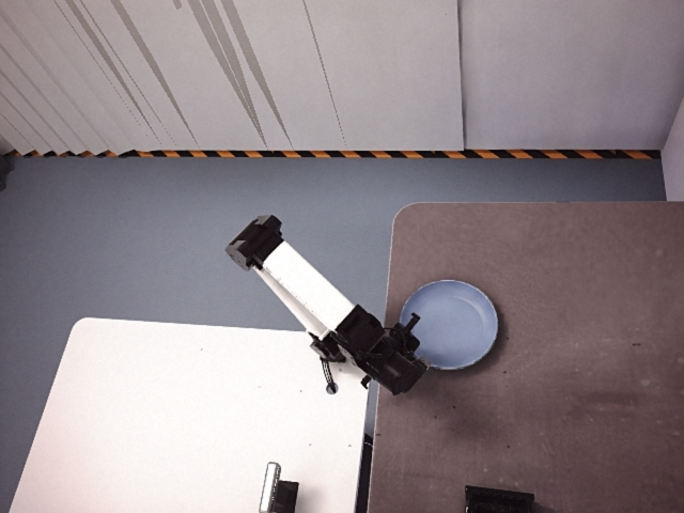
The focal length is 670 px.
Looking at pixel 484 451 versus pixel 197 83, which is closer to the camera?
pixel 484 451

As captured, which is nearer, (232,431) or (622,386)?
(622,386)

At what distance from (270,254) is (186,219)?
5.221 ft

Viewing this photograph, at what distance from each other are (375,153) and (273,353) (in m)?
1.331

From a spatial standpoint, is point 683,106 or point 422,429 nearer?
point 422,429

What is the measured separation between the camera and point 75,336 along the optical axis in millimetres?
1548

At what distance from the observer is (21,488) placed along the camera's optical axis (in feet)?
4.580

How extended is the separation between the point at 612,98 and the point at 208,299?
1.531 metres

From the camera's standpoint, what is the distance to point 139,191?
2.716 metres

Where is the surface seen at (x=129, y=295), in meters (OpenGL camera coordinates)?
(-0.792, -0.146, -2.487)

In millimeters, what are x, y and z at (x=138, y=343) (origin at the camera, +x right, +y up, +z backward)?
(-461, -197, -1508)

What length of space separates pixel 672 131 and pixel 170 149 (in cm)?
187.8

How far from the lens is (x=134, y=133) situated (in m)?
2.659

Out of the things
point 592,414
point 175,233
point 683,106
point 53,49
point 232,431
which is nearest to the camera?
point 592,414

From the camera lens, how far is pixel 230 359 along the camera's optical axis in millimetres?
1448

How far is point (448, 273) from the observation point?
57.08 inches

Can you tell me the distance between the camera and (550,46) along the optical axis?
6.499 ft

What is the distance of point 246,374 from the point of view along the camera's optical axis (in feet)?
4.673

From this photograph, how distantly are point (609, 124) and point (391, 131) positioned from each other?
2.447 ft

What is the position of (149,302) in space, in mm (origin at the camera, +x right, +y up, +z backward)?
(-711, -171, -2456)

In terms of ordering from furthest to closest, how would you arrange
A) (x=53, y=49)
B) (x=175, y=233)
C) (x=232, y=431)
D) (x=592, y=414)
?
(x=175, y=233), (x=53, y=49), (x=232, y=431), (x=592, y=414)

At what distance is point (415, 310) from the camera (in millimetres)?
1405

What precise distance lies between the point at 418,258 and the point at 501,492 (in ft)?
1.746
